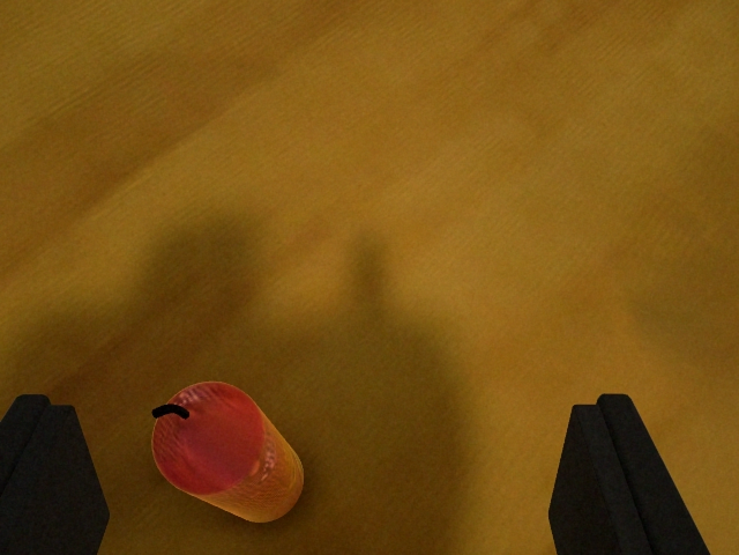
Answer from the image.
From the fingertips, the distance to the candle comes to 2.7 in.
The left/right displacement of the surface at [471, 431] relative to the tool tip is 1.5 in to the right.
With respect to the gripper tips, the lateral displacement of the surface at [201, 7] is 2.6 in to the left.
